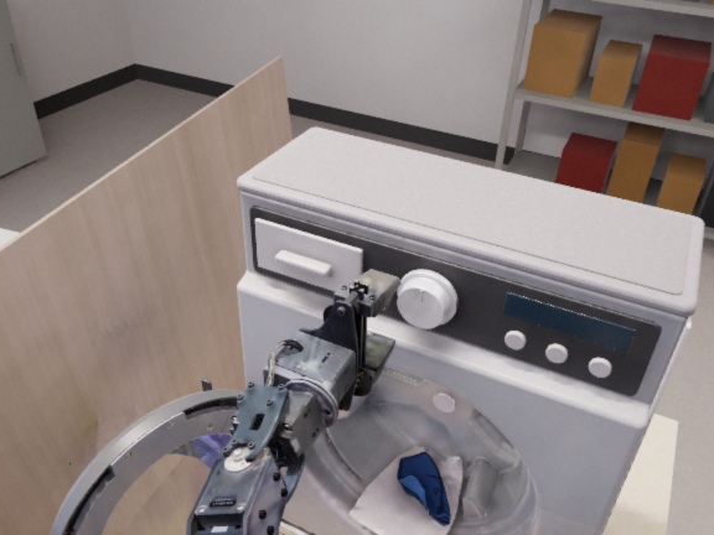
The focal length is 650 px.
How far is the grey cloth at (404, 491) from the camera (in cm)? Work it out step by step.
True size ≈ 10.6 cm
Endpoints: (364, 491), (459, 491)
Size in the image = 459 - 364 = 95 px
Depth = focal length × true size / size in the image = 650 × 10.6 / 95 = 72.5 cm
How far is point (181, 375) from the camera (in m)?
1.363
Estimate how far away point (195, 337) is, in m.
1.397
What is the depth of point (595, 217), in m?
0.518
